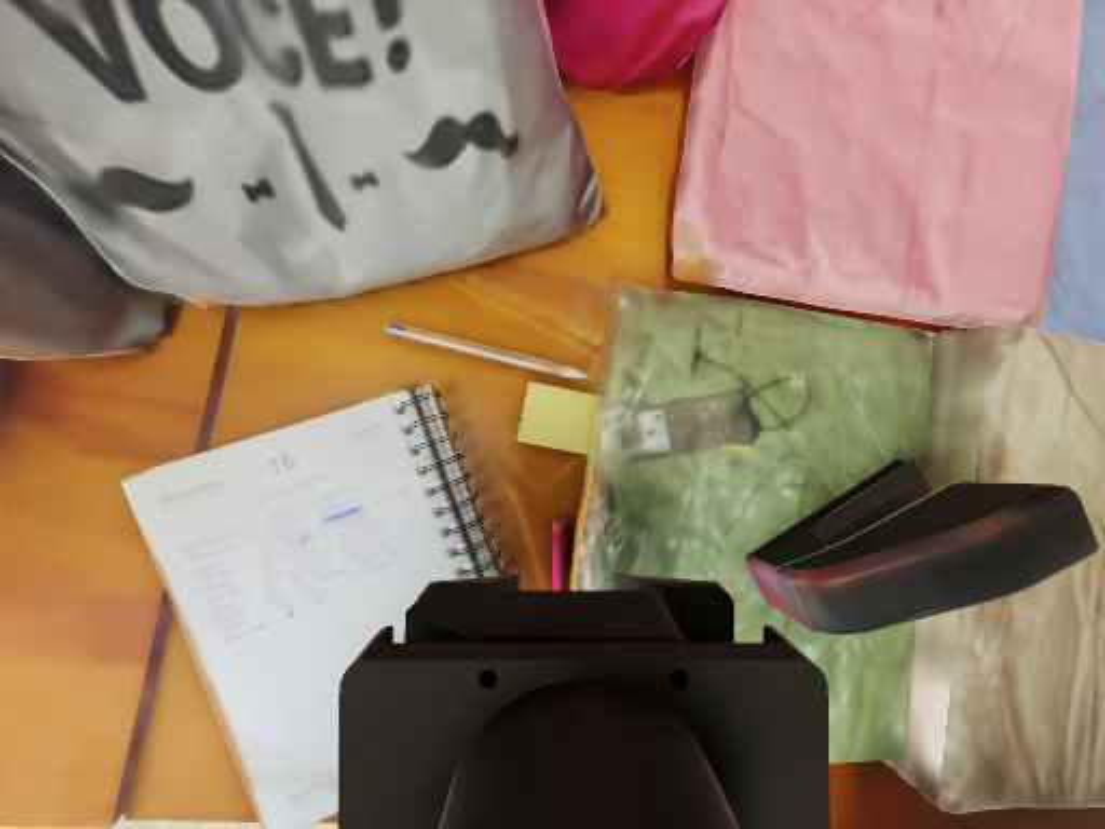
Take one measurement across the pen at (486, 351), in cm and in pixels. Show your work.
Actual span ≈ 12.7 cm
Edges: (384, 327), (591, 377)
Span in pixels = √((591 - 384)² + (377 - 327)²) = 213 px
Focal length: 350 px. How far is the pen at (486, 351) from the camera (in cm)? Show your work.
Depth = focal length · actual span / span in pixels = 350 · 12.7 / 213 = 20.9 cm
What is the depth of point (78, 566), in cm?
18.7
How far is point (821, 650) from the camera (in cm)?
22.8
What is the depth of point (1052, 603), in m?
0.223
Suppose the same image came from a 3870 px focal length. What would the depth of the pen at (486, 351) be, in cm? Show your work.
Depth = focal length · actual span / span in pixels = 3870 · 12.7 / 213 = 230.7 cm
